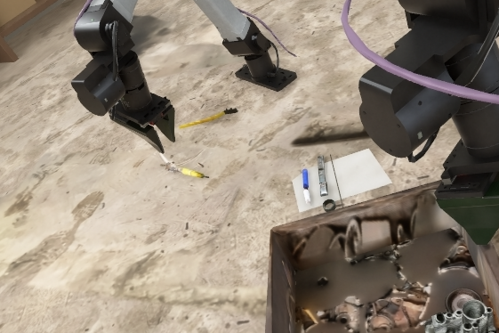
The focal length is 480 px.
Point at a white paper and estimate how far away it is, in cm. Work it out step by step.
Position in the image: (364, 164)
Edge pixels: (337, 180), (380, 165)
Size in pixels = √((380 − 337)² + (180 − 165)²) = 46 px
Real size ≈ 8.2 cm
Depth = focal length × real size / size in pixels = 480 × 8.2 / 46 = 85.6 cm
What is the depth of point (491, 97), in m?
0.29
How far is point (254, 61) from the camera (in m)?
1.18
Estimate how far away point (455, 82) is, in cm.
35.1
